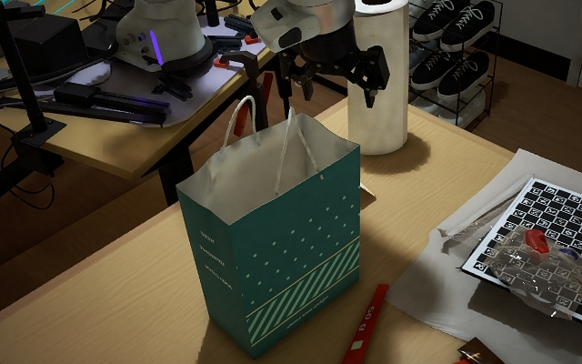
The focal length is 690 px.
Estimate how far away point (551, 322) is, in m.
0.974
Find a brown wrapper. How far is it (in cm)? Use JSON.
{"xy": [473, 349], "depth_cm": 93.9}
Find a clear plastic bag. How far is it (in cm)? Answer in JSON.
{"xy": [539, 282], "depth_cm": 93.8}
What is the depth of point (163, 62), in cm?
146.3
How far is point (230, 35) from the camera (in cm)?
163.8
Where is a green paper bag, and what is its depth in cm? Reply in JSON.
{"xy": [288, 206], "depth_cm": 85.0}
